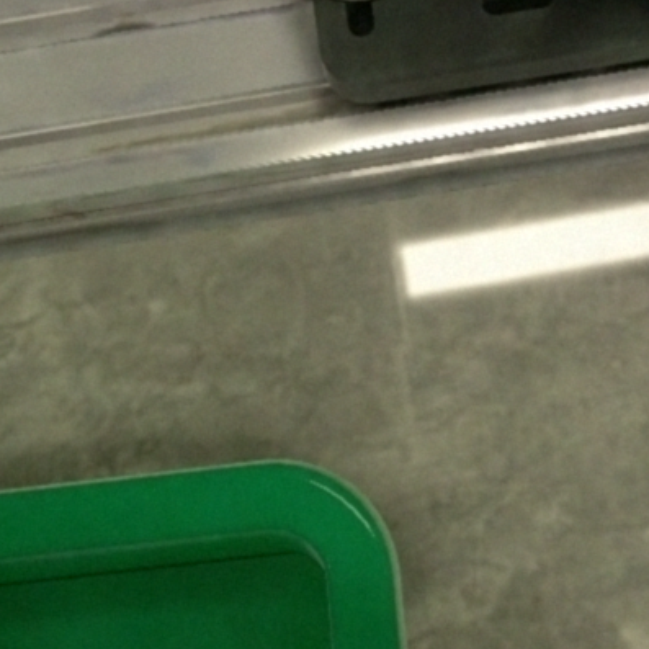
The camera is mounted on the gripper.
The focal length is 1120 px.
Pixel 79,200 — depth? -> 0.27 m, roughly.
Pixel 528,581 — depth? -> 0.24 m, roughly.
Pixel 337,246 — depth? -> 0.26 m, roughly.
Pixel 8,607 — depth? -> 0.25 m, roughly.
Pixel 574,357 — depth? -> 0.25 m, roughly.
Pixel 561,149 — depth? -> 0.28 m, roughly.
